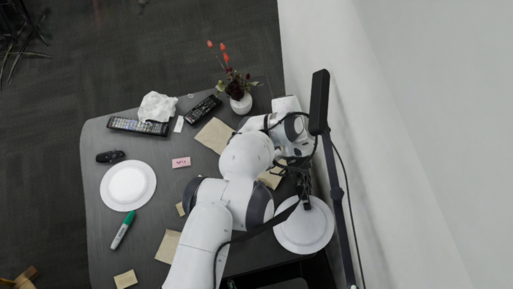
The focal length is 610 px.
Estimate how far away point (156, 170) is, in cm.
202.5
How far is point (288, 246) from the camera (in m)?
1.841
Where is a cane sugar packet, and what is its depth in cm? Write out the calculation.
Location: (127, 276)
Opposite edges: (115, 283), (135, 275)
Apparent size = √((135 − 115)² + (283 − 275)²) = 22 px
True size ≈ 6.2 cm
Distance from the camera = focal length × true size / apparent size = 610 × 6.2 / 22 = 171.9 cm
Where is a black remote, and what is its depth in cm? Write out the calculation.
Location: (195, 115)
Opposite edges: (186, 122), (218, 97)
Apparent size = √((218 − 186)² + (122 − 97)²) = 41 px
True size ≈ 14.4 cm
Distance from the camera = focal length × true size / apparent size = 610 × 14.4 / 41 = 214.2 cm
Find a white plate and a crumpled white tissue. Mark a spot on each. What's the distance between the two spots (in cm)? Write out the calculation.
White plate: at (124, 182), depth ≈ 200.0 cm
Crumpled white tissue: at (156, 103), depth ≈ 210.7 cm
Offset across the image ≈ 27.9 cm
Depth offset = 210.7 − 200.0 = 10.7 cm
Straight-line distance = √(offset across the image² + depth offset²) = √(27.9² + 10.7²) = 29.9 cm
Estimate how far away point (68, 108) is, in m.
3.252
